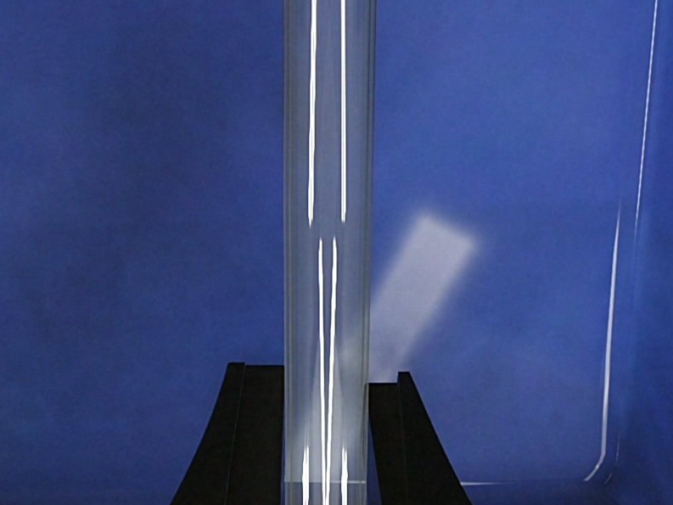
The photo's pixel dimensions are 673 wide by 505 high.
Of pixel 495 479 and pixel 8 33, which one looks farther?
pixel 495 479

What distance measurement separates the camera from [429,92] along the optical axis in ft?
0.510

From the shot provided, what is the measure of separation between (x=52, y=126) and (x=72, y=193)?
0.020 meters

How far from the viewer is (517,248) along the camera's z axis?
6.54 inches

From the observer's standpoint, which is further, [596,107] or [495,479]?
[495,479]

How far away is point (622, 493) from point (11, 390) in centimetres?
19.4

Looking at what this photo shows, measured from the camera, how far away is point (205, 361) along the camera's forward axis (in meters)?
0.166

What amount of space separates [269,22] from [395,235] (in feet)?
0.233

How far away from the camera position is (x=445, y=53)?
154mm

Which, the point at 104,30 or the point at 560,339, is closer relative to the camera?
the point at 104,30

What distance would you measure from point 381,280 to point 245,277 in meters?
0.041

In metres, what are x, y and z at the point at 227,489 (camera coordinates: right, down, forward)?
(-0.021, 0.045, 0.102)

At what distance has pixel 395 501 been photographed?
0.339 feet

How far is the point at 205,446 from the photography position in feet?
0.358

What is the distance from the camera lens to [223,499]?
9.9 centimetres

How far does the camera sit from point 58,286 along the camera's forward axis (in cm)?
15.8

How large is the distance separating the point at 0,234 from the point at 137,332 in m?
0.049

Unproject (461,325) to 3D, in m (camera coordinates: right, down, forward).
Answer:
(0.038, 0.023, 0.170)

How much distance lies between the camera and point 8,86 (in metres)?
0.146

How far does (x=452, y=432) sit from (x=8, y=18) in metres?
0.180

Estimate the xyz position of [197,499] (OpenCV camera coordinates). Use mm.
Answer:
(-26, 45, 98)
